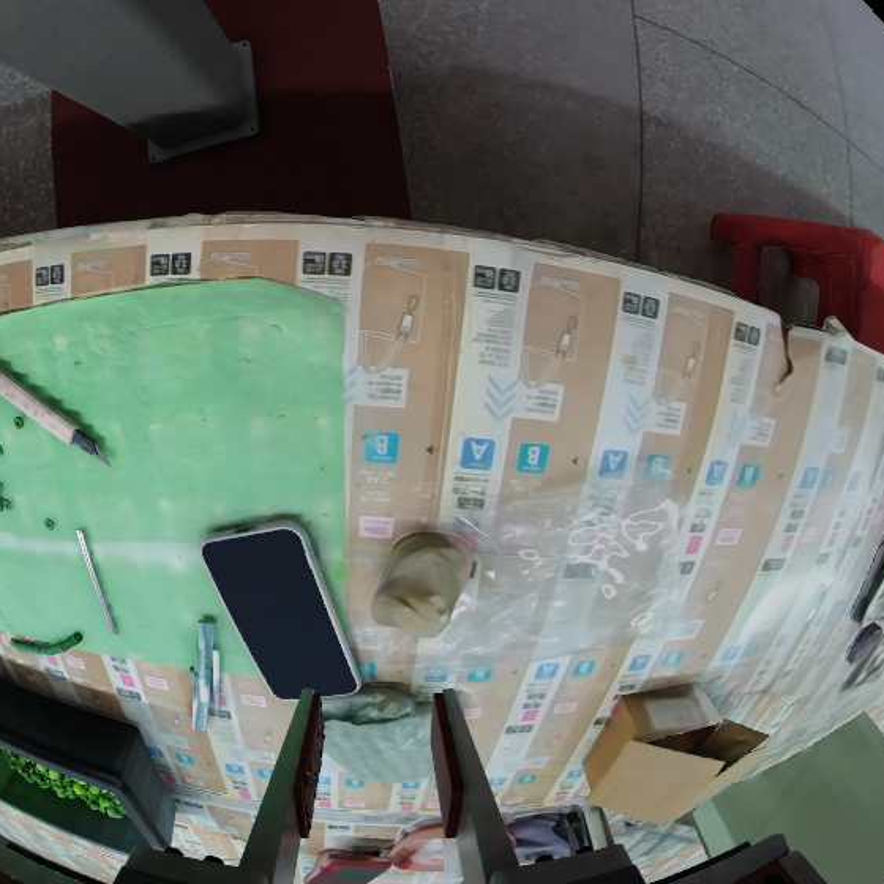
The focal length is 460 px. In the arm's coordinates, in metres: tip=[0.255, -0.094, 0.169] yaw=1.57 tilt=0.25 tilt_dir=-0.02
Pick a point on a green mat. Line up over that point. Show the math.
Green mat: at (256, 397)
Going straight down, the gripper lands at: (379, 495)
Gap right in the picture ≈ -0.072 m
Gap up in the picture ≈ 0.064 m
Picture right, in the arm's axes = (cos(yaw), sin(yaw)) = (cos(1.57), sin(1.57)) = (0.001, 1.000)
Picture up, in the arm's axes = (-sin(yaw), cos(yaw)) = (-1.000, 0.001)
Move = gap right * picture right + gap up * picture up = -0.072 * (0.001, 1.000) + 0.064 * (-1.000, 0.001) = (-0.064, -0.072) m
Goal = tip + move = (0.255, -0.094) + (-0.064, -0.072) = (0.191, -0.166) m
Length of the move = sqrt((-0.064)^2 + (-0.072)^2) = 0.096 m
Already lined up (within 0.02 m)? 0.096 >= 0.02, so no
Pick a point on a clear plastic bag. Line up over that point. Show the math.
Clear plastic bag: at (548, 602)
Going straight down, the gripper lands at: (379, 495)
Gap right in the picture ≈ 0.126 m
Gap up in the picture ≈ -0.089 m
Picture right, in the arm's axes = (cos(yaw), sin(yaw)) = (cos(1.57), sin(1.57)) = (0.001, 1.000)
Picture up, in the arm's axes = (-sin(yaw), cos(yaw)) = (-1.000, 0.001)
Move = gap right * picture right + gap up * picture up = 0.126 * (0.001, 1.000) + (-0.089) * (-1.000, 0.001) = (0.089, 0.126) m
Goal = tip + move = (0.255, -0.094) + (0.089, 0.126) = (0.344, 0.032) m
Length of the move = sqrt(0.089^2 + 0.126^2) = 0.154 m
Already lined up (within 0.02 m)? 0.154 >= 0.02, so no
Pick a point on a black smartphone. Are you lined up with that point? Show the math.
Black smartphone: at (262, 584)
Going straight down, the gripper lands at: (379, 495)
Gap right in the picture ≈ -0.079 m
Gap up in the picture ≈ -0.064 m
Picture right, in the arm's axes = (cos(yaw), sin(yaw)) = (cos(1.57), sin(1.57)) = (0.001, 1.000)
Picture up, in the arm's axes = (-sin(yaw), cos(yaw)) = (-1.000, 0.001)
Move = gap right * picture right + gap up * picture up = -0.079 * (0.001, 1.000) + (-0.064) * (-1.000, 0.001) = (0.064, -0.079) m
Goal = tip + move = (0.255, -0.094) + (0.064, -0.079) = (0.319, -0.173) m
Length of the move = sqrt(0.064^2 + (-0.079)^2) = 0.102 m
Lined up (within 0.02 m)? 0.102 >= 0.02, so no
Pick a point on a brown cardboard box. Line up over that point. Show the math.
Brown cardboard box: at (655, 760)
Going straight down, the gripper lands at: (379, 495)
Gap right in the picture ≈ 0.255 m
Gap up in the picture ≈ -0.247 m
Picture right, in the arm's axes = (cos(yaw), sin(yaw)) = (cos(1.57), sin(1.57)) = (0.001, 1.000)
Picture up, in the arm's axes = (-sin(yaw), cos(yaw)) = (-1.000, 0.001)
Move = gap right * picture right + gap up * picture up = 0.255 * (0.001, 1.000) + (-0.247) * (-1.000, 0.001) = (0.247, 0.255) m
Goal = tip + move = (0.255, -0.094) + (0.247, 0.255) = (0.502, 0.161) m
Length of the move = sqrt(0.247^2 + 0.255^2) = 0.355 m
Already lined up (within 0.02 m)? 0.355 >= 0.02, so no
